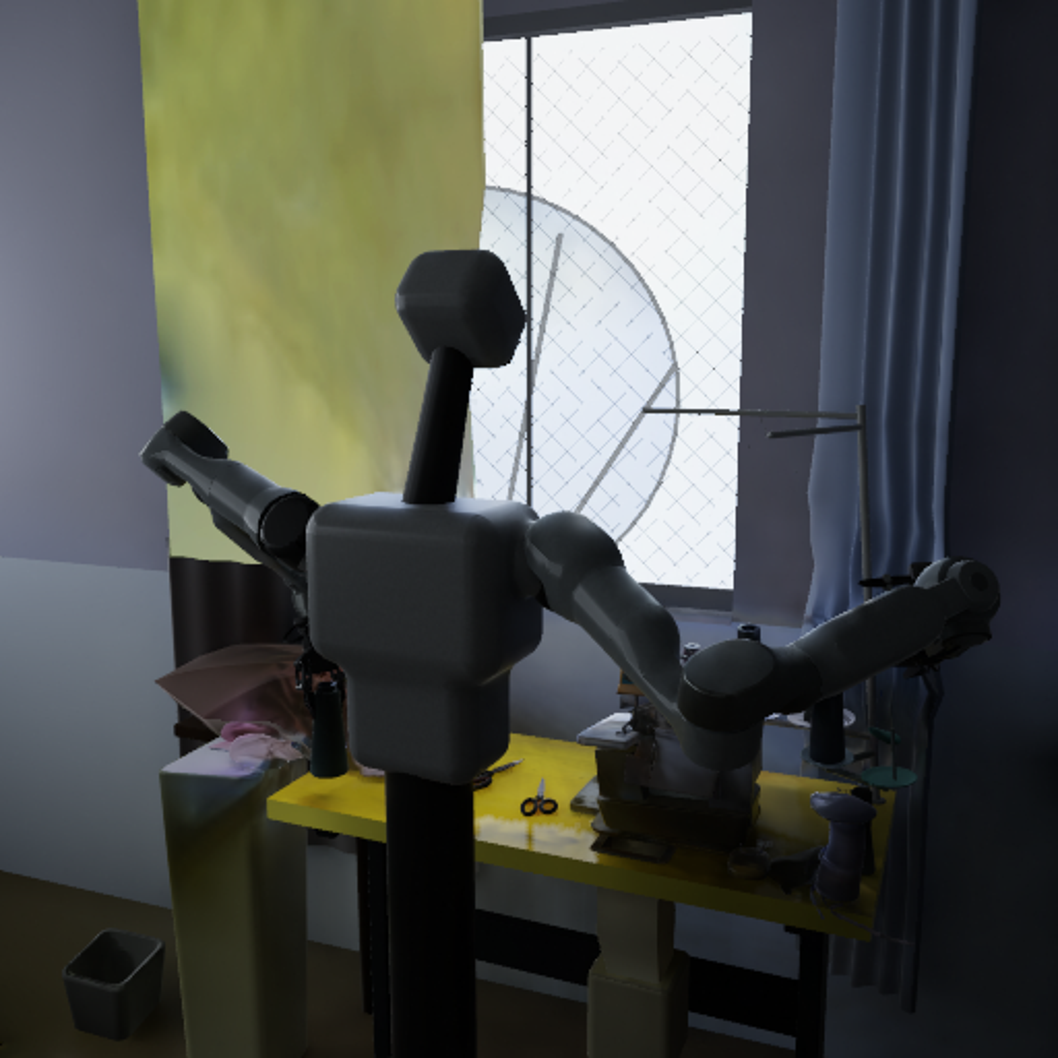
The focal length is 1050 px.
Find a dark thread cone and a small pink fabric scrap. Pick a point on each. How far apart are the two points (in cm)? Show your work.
Dark thread cone: at (327, 757), depth ~ 197.9 cm
Small pink fabric scrap: at (249, 747), depth ~ 217.8 cm
Difference in the image plane ~ 20.2 cm
Depth difference = 217.8 - 197.9 = 19.9 cm
Straight-line distance = sqrt(difference in the image plane**2 + depth difference**2) = sqrt(20.2**2 + 19.9**2) = 28.4 cm
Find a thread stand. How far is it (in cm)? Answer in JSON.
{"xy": [660, 410], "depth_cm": 206.2}
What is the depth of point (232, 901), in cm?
215.6
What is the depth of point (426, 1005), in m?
1.527
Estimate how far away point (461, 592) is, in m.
1.350
